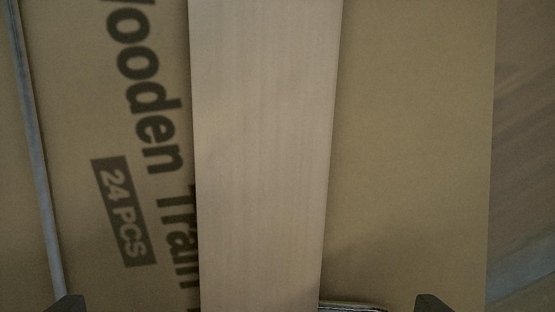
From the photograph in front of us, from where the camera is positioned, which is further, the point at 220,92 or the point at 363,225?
the point at 363,225

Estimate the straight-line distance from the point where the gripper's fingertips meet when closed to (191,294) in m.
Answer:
0.050

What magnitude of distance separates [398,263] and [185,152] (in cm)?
6.1

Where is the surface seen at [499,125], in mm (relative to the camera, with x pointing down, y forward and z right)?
(-10, 205, 76)

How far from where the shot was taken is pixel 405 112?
5.18 inches

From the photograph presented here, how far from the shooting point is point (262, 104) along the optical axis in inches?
4.59

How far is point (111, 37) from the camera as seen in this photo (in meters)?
0.122

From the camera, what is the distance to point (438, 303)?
0.101 metres

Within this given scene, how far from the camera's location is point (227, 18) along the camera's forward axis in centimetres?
10.9

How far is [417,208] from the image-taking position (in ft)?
0.472

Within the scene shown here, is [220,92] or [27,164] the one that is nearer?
[220,92]

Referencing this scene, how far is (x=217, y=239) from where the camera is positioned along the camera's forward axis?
13.3 centimetres

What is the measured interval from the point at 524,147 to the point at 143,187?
137 millimetres

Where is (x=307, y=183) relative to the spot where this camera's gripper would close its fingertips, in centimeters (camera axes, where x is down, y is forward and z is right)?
(-2.4, 1.5, 1.1)

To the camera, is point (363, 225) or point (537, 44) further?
point (537, 44)

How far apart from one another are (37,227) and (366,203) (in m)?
0.079

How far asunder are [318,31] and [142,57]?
0.039m

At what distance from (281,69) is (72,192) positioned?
0.061 meters

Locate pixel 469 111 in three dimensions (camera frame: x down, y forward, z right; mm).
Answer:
(-10, 132, 42)

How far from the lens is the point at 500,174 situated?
0.215 metres

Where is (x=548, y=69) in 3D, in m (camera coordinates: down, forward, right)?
(-0.028, 0.195, 0.088)

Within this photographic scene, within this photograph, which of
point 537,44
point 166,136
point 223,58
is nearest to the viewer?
point 223,58

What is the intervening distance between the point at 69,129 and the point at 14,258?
0.040 meters

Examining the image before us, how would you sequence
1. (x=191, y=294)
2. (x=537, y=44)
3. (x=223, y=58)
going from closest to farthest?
(x=223, y=58), (x=191, y=294), (x=537, y=44)

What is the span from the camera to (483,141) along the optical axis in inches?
5.33

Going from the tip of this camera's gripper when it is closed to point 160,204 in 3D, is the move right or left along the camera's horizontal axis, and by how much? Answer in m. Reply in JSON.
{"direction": "left", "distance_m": 0.023}
